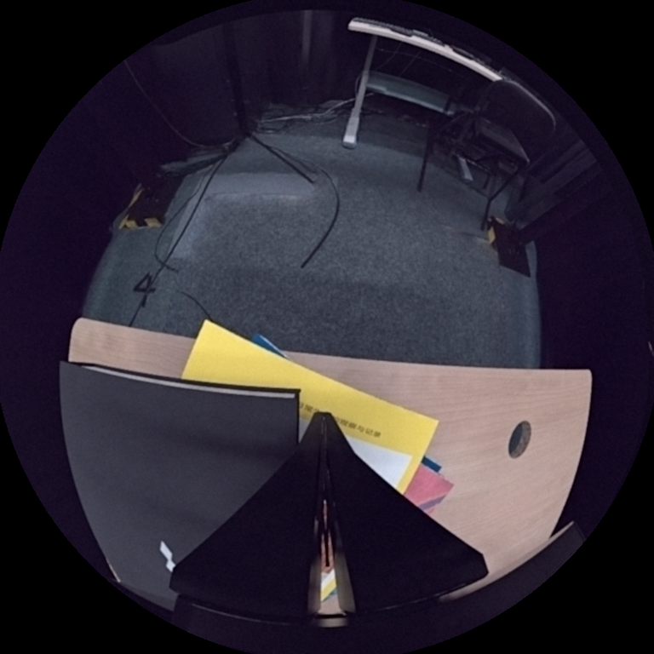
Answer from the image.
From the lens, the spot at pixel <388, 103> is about 1073 millimeters away.
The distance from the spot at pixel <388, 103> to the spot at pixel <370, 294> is 1528 millimeters.
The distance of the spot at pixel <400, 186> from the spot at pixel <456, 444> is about 1223 millimeters.
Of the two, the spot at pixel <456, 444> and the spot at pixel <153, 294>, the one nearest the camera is the spot at pixel <456, 444>.
